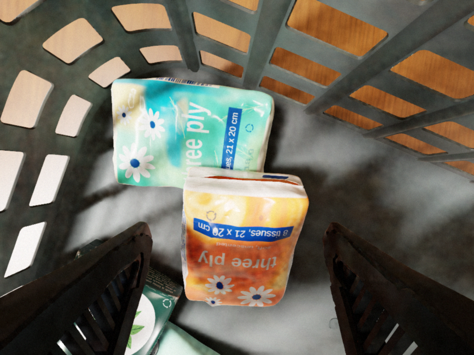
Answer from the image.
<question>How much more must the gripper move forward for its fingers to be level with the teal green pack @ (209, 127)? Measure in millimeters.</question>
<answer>29</answer>
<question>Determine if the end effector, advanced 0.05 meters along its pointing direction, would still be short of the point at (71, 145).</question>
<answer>no</answer>
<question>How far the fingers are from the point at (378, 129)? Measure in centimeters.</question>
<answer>8.8</answer>
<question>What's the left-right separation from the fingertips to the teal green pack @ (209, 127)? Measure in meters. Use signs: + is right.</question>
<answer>-0.012</answer>
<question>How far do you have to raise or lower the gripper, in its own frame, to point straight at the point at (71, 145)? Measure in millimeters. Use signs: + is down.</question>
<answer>-27</answer>
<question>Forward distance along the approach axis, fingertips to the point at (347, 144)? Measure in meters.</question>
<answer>0.060</answer>
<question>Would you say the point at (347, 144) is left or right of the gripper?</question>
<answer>right</answer>
